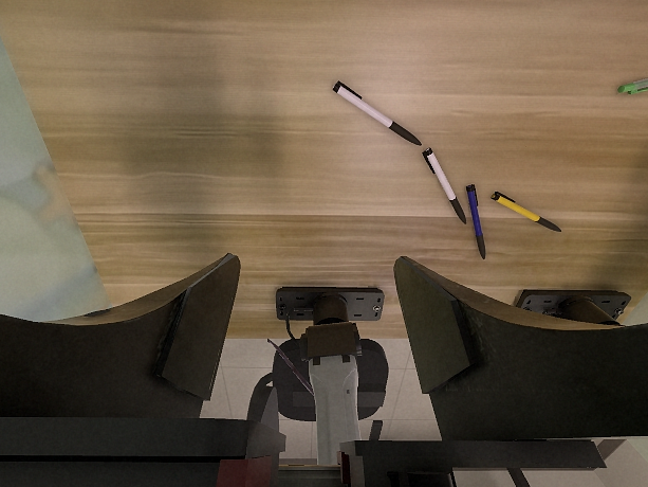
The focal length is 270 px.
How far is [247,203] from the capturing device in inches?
16.55

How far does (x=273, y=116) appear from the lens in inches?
14.15

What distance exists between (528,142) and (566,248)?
22.2cm

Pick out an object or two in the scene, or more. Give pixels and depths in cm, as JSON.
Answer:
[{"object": "yellow pen", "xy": [508, 202], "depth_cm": 43.0}, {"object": "white pen", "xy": [442, 177], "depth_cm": 40.4}, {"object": "blue pen", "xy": [473, 200], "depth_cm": 42.5}]

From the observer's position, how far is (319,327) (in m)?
0.40

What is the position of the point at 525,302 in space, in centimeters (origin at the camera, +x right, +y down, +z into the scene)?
(37.4, 10.7, 52.2)

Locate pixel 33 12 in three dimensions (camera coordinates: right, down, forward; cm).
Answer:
(-34.1, -27.1, 29.0)

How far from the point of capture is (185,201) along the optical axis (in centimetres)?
41.4

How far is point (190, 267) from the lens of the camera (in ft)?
1.56

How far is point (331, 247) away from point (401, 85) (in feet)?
0.85

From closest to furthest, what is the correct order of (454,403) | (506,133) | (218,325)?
(454,403) → (218,325) → (506,133)

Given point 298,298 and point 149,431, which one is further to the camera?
point 298,298

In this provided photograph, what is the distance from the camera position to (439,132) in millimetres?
382

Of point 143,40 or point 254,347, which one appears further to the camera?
point 254,347

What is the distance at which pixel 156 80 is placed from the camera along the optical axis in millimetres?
331

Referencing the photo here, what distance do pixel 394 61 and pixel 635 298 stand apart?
65.5 centimetres

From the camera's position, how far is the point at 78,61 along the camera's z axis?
31.6 cm

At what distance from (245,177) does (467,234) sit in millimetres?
378
